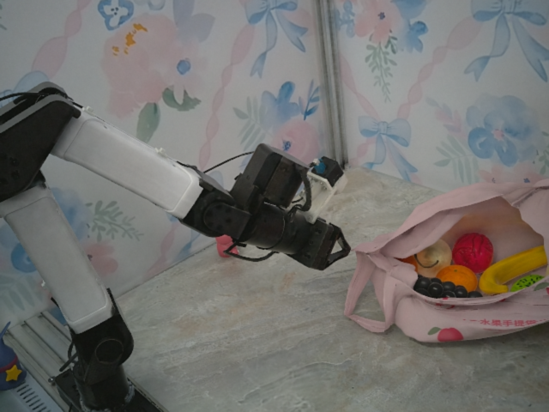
> Given 2000 mm, is the yellow banana at column 487, row 280 nearer the camera than that?
yes
> Given 370 mm, is point column 322, row 164 nearer the camera than that?
no
> Given 500 mm, is point column 349, row 337 nearer the camera than that?
no
> Given 1200 mm, is point column 71, row 267 nearer the camera than that?
yes
> Given 500 mm, is point column 297, row 398 nearer the camera than that?
no
> Given 420 mm, is point column 60, row 370 nearer the camera than that?
no
